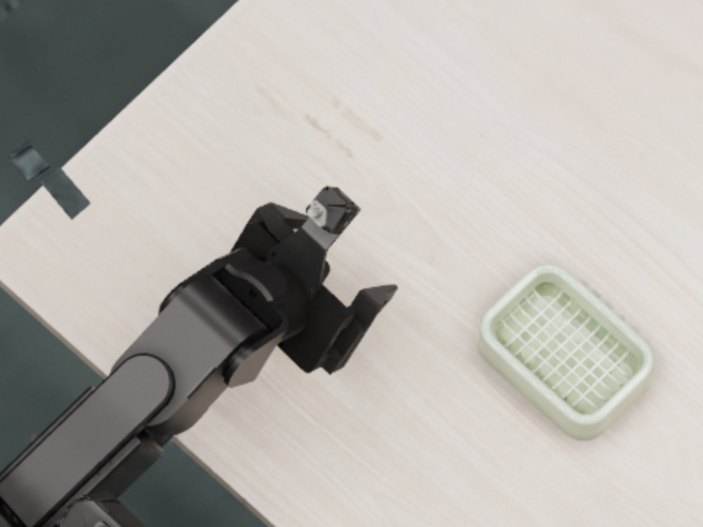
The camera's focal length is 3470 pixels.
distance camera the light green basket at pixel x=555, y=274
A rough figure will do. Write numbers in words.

Two hundred sixty-two centimetres.

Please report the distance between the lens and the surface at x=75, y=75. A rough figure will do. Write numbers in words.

Three hundred forty-one centimetres.

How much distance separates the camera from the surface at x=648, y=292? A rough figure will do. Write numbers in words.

Two hundred sixty-five centimetres.

